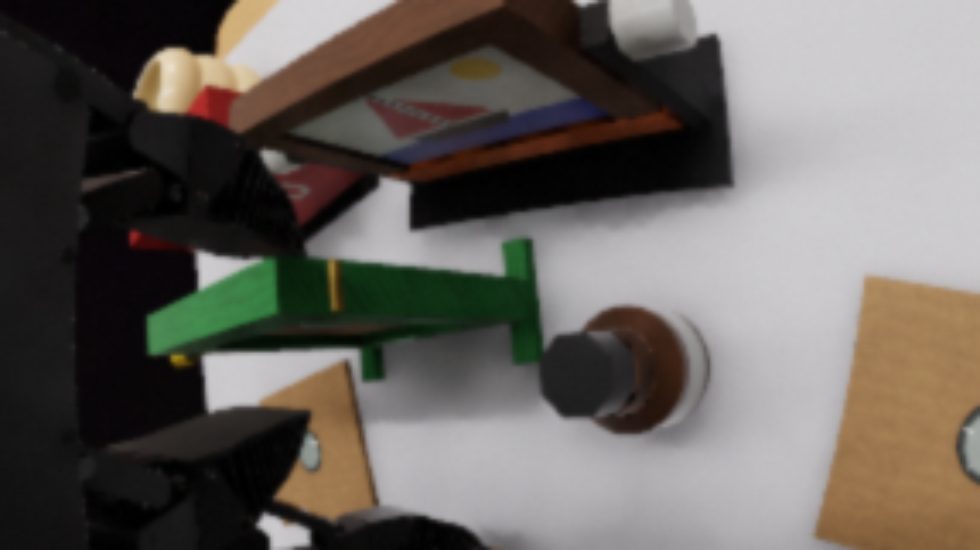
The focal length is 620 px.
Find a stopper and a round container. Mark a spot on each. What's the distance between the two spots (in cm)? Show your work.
Stopper: at (578, 391), depth: about 21.3 cm
Round container: at (664, 356), depth: about 22.6 cm
Gap across the image: about 3.7 cm
Depth gap = 22.6 - 21.3 = 1.3 cm
Straight-line distance = sqrt(gap across the image^2 + depth gap^2) = sqrt(3.7^2 + 1.3^2) = 3.9 cm
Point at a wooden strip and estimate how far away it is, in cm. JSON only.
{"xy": [510, 152], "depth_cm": 28.1}
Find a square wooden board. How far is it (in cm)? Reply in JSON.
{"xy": [964, 391], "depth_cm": 17.6}
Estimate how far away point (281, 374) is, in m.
0.468
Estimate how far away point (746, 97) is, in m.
0.232
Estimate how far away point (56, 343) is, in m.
0.068
